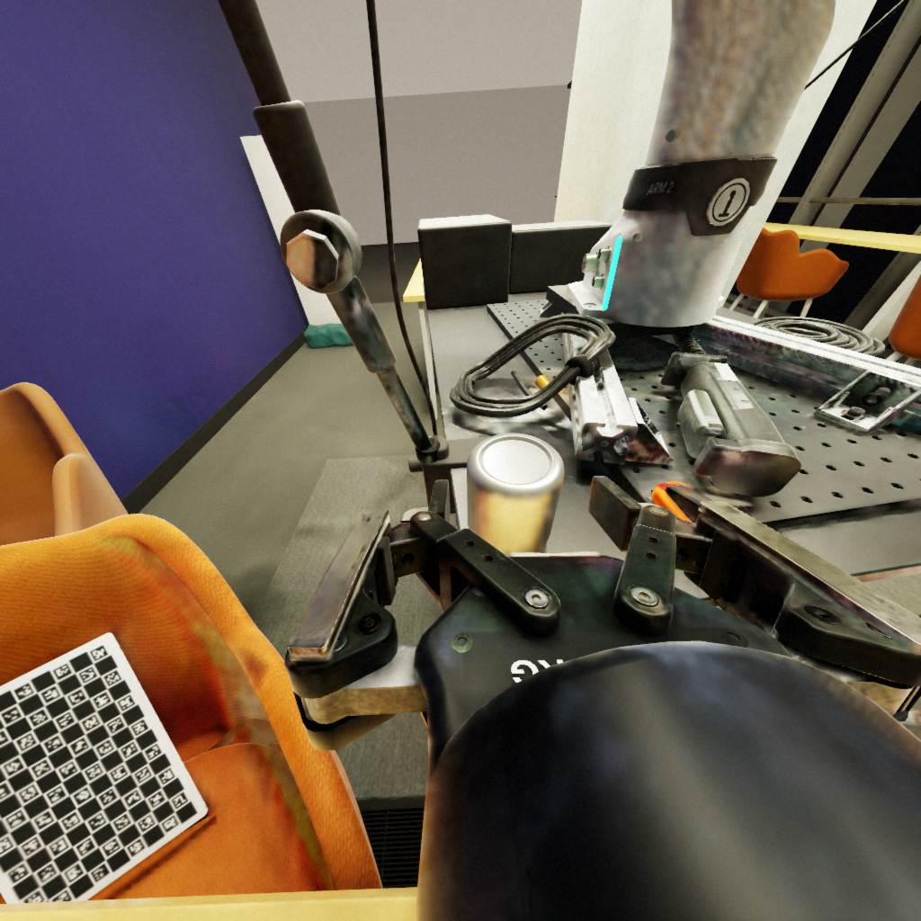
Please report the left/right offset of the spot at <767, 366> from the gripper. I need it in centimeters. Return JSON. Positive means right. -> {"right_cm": 32}
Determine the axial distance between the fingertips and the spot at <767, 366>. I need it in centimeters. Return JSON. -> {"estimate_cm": 21}
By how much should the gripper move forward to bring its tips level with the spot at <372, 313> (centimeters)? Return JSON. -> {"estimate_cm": 6}
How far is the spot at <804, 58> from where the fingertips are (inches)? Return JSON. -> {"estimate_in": 16}
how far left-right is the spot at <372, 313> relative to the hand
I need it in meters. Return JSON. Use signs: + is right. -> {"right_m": -0.09}
